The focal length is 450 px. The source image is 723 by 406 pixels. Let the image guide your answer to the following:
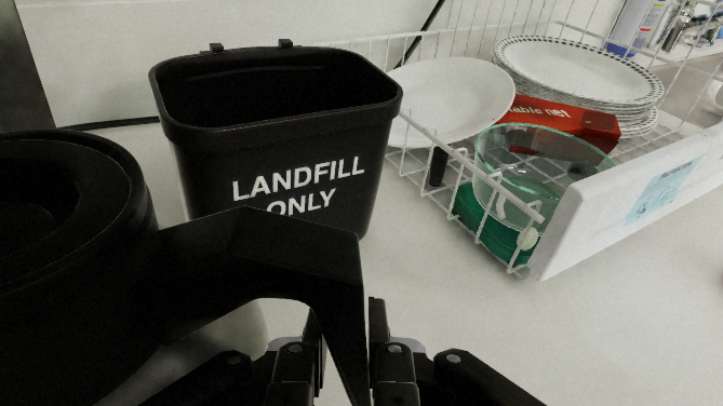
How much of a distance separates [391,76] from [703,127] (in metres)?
0.930

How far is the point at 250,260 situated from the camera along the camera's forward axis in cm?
13.3

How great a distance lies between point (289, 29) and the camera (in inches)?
25.19

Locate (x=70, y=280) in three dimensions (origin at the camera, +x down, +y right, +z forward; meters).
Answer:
(0.020, -0.075, 0.116)

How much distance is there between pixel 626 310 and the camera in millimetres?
433

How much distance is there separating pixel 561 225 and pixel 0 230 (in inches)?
13.82

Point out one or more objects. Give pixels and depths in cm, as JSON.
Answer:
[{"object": "white plate", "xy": [619, 75], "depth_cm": 77.0}]

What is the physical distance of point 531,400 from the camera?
0.122 metres

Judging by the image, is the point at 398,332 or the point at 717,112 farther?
the point at 717,112

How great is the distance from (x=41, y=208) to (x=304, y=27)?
1.860 feet

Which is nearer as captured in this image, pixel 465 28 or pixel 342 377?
pixel 342 377

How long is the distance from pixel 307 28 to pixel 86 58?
28.7 centimetres

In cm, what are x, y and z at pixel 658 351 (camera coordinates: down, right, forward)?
(12.9, 25.7, 39.9)

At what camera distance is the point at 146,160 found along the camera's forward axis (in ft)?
1.746

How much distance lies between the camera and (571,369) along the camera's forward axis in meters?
0.373

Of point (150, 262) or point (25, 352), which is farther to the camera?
point (150, 262)

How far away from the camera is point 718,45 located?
1.230 metres

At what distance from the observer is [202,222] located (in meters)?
0.148
